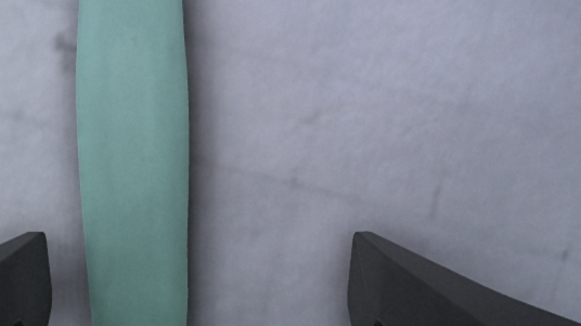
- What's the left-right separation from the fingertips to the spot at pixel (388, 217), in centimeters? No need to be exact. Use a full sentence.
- I need to move sideways to line up with the spot at pixel (388, 217), and the move is 3 cm to the right.
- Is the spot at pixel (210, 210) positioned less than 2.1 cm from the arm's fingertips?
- Yes
